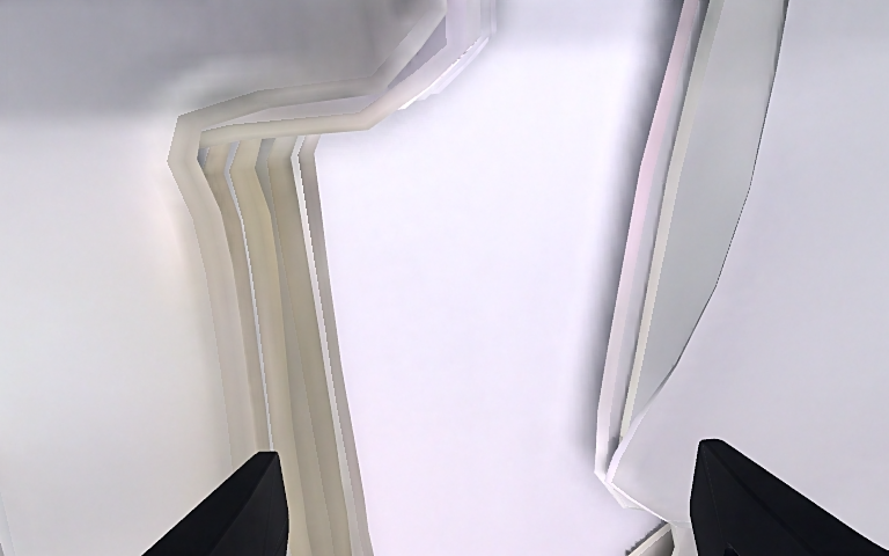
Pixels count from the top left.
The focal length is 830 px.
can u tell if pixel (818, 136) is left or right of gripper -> Should be right.
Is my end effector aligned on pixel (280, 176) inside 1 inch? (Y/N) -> N.
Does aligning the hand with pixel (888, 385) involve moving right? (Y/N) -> Y.
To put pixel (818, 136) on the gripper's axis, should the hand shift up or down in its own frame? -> Move up.
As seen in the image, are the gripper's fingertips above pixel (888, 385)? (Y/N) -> N.
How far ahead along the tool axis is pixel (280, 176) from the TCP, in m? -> It's 0.127 metres.
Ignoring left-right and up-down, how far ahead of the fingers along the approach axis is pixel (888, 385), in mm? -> 111 millimetres forward.
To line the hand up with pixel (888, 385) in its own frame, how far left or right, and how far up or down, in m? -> It's 0.128 metres right and 0.067 metres down.
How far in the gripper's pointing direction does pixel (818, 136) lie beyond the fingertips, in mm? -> Approx. 113 millimetres.
